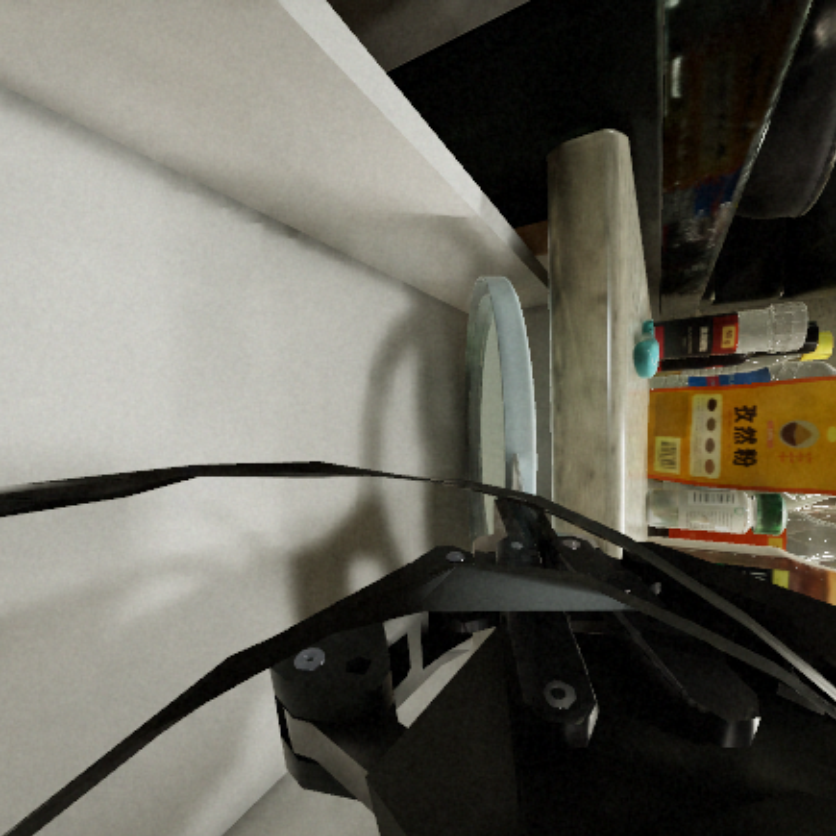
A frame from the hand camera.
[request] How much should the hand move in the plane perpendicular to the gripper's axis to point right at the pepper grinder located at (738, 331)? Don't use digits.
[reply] Right twenty-nine centimetres and up seven centimetres.
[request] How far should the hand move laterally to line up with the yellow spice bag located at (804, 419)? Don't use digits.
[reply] Right thirty-four centimetres.
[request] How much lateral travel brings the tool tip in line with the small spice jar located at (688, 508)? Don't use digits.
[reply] Right twenty-two centimetres.
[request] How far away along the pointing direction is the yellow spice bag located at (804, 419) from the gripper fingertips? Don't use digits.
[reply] Twenty-six centimetres.
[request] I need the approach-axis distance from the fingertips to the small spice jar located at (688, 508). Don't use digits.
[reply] Twenty-four centimetres.
